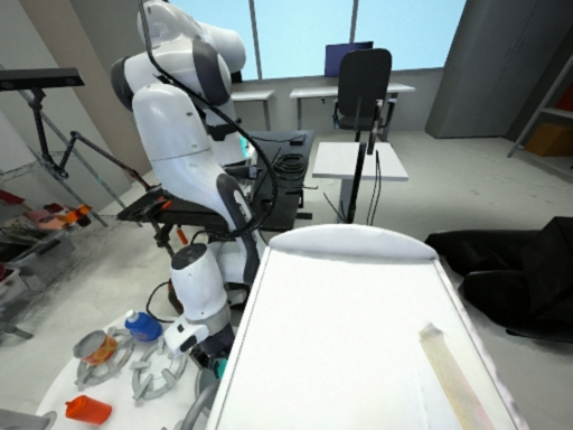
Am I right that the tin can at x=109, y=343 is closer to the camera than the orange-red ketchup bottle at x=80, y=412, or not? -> No.
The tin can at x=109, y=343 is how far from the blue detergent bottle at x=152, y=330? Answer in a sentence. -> I'd say 0.102m.
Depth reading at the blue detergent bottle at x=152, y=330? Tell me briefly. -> About 0.555m from the camera.
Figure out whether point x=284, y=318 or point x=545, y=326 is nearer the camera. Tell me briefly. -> point x=284, y=318
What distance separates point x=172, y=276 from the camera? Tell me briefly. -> About 0.363m from the camera.
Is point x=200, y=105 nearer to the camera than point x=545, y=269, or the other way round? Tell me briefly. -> Looks like point x=200, y=105.
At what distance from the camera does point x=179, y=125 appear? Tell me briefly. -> 0.317m or so.
